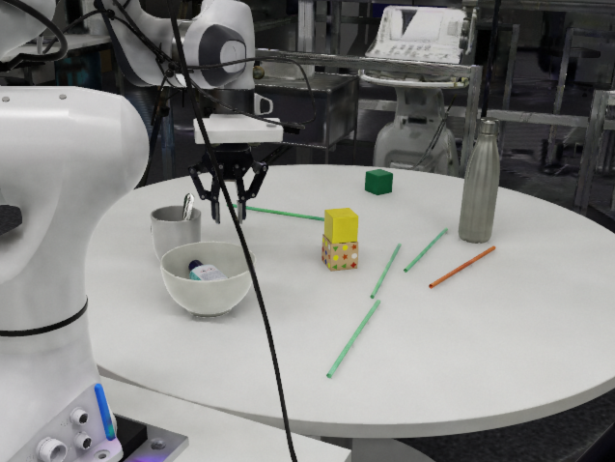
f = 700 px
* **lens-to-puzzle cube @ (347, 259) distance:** 1298 mm
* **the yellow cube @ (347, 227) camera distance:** 1275 mm
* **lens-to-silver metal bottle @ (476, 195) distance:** 1404 mm
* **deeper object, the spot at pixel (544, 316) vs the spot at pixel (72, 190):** The spot at pixel (544, 316)
